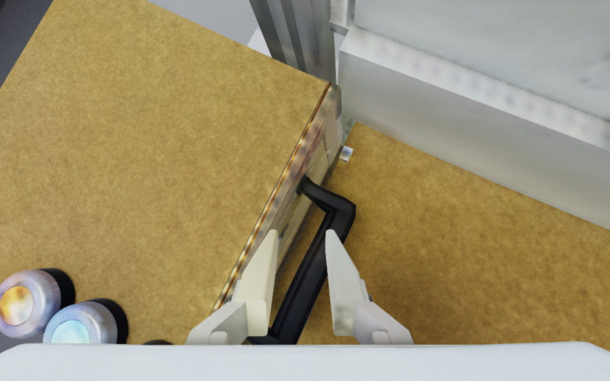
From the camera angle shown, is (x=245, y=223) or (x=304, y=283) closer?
(x=245, y=223)

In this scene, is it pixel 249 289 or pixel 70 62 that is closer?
pixel 249 289

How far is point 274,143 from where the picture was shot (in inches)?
14.60

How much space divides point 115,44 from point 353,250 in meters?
0.466

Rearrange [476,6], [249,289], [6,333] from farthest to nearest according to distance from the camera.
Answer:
[6,333] → [476,6] → [249,289]

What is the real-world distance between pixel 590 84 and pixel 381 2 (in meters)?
0.192

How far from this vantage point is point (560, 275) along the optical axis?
1.656 ft

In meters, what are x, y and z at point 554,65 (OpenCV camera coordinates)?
(0.212, -0.106, 0.269)

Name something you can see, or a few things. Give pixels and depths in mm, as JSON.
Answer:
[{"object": "blue light button", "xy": [102, 311], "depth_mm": 335}]

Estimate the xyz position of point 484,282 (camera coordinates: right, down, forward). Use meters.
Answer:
(0.292, 0.150, 0.516)

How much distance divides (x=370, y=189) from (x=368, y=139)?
0.300ft

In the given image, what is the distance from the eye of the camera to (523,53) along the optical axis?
0.894ft

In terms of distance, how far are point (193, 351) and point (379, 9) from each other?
1.045ft

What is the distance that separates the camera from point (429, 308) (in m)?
0.520

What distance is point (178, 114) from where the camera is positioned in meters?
0.393

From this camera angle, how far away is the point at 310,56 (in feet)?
1.254

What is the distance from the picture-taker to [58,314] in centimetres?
32.8

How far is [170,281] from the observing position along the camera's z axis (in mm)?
359
